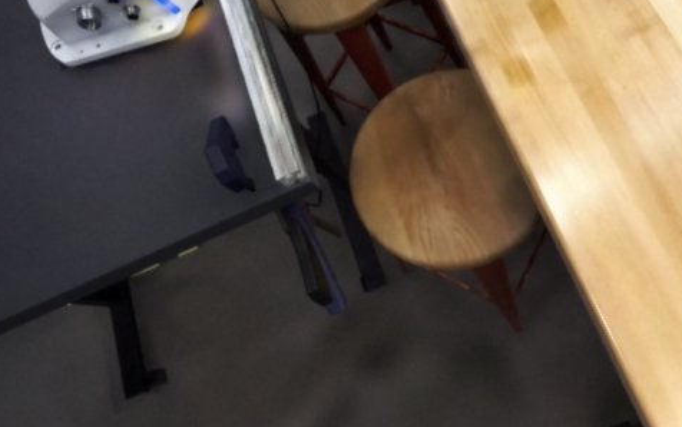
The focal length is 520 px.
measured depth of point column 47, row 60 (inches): 29.0
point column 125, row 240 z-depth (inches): 24.8
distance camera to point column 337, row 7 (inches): 37.3
